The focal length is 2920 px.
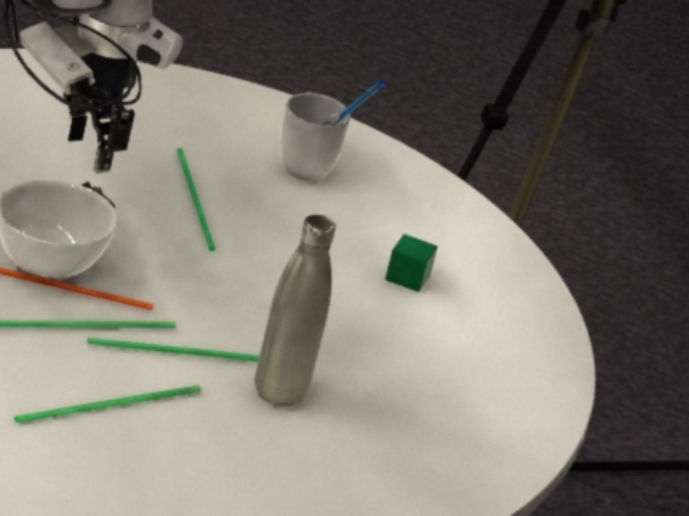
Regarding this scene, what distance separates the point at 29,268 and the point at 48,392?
0.748 ft

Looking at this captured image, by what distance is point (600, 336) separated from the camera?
525.5 cm

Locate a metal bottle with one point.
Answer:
(282, 387)

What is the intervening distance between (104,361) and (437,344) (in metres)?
0.452

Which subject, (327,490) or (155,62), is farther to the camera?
(155,62)

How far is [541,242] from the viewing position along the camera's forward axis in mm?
5492

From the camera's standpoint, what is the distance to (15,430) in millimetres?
3413

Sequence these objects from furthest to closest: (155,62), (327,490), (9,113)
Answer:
(9,113), (155,62), (327,490)

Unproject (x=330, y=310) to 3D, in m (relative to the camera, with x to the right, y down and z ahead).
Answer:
(-0.018, 0.068, 3.771)

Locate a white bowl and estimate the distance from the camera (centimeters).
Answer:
(69, 232), 375.8 centimeters

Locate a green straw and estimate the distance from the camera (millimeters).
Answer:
(122, 402), 3496 millimeters

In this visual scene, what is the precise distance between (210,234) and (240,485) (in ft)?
1.755

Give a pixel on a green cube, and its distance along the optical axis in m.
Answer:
(412, 263), 3.832 m

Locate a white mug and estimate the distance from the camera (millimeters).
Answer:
(313, 161), 4006 millimeters

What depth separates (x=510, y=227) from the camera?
404.2 centimetres

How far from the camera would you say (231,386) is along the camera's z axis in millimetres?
3580

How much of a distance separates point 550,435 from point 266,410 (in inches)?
14.23

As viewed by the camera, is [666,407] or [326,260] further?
[666,407]

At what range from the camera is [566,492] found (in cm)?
482.3

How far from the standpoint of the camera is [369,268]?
3.876m

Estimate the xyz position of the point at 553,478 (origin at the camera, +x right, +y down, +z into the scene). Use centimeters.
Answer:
(25.4, 26.8, 355.4)

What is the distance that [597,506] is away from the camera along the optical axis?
15.770 feet
